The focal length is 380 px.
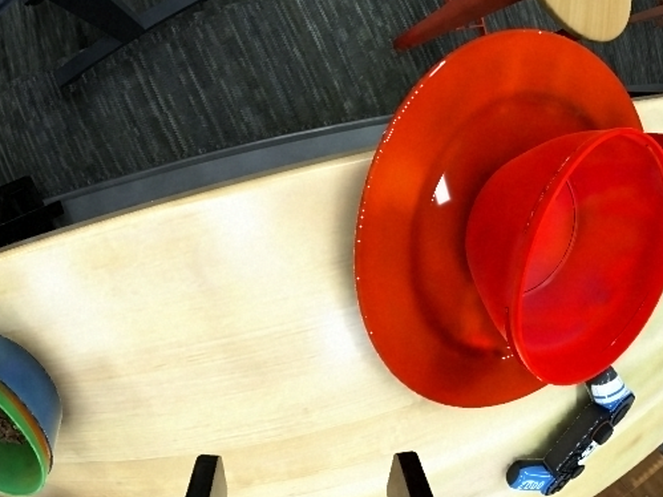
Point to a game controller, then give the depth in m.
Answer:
[522,477], 0.308 m

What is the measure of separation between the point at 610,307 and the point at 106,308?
32.4 cm

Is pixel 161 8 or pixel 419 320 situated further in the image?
pixel 161 8

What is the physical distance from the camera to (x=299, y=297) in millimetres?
227

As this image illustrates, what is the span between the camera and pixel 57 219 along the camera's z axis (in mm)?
1070

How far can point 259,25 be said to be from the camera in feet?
3.316

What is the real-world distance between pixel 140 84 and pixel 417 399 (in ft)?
3.777

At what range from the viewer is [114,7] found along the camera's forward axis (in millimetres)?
643

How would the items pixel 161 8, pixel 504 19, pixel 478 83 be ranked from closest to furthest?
pixel 478 83, pixel 161 8, pixel 504 19

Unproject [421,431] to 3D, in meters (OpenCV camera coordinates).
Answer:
(0.075, 0.148, 0.284)

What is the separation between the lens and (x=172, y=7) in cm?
87.4

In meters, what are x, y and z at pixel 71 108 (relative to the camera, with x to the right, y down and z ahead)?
(-0.829, -0.443, 0.972)

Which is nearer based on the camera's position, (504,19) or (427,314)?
(427,314)

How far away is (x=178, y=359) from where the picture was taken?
0.225 metres

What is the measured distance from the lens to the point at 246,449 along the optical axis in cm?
25.8

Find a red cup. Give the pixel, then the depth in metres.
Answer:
(582,214), 0.238 metres

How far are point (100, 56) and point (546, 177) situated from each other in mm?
1172

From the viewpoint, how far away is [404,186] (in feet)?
0.654

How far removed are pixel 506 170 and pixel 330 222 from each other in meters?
0.103

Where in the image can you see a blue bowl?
(29,391)
